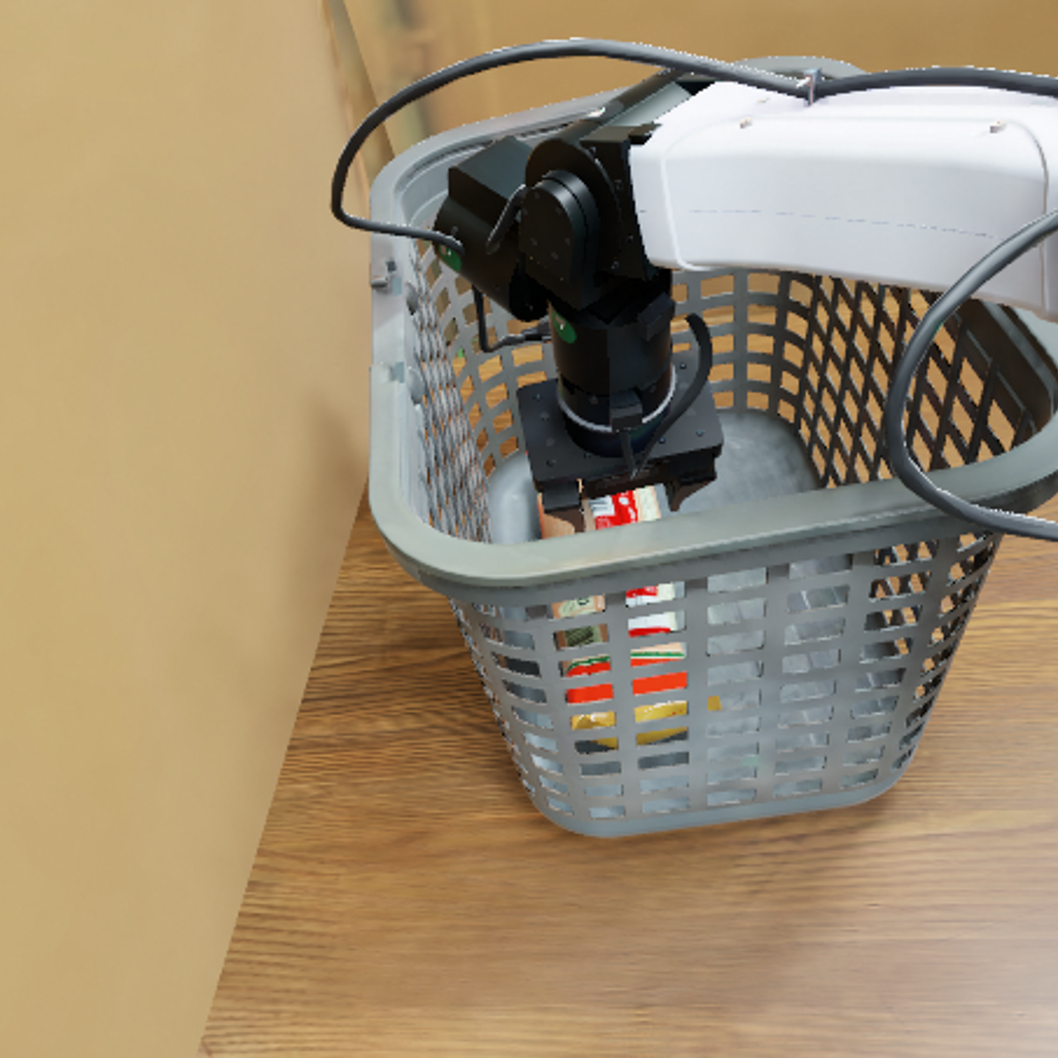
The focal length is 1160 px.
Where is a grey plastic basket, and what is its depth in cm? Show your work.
Position in the image: (804, 557)
Edges: (373, 524), (985, 580)
Span in pixels = sqrt((985 - 373)**2 + (580 - 524)**2) = 615 px
Actual span ~ 26.9 cm
Depth = focal length * actual span / span in pixels = 1160 * 26.9 / 615 = 50.7 cm
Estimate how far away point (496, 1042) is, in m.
0.628
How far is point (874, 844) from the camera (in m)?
0.656
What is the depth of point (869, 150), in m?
0.370
